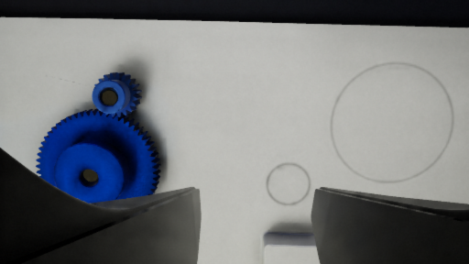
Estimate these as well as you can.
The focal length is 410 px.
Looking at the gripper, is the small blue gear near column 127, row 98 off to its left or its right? Left
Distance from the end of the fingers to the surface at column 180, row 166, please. 11 cm
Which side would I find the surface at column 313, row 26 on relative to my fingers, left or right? Right
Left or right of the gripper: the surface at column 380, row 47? Right
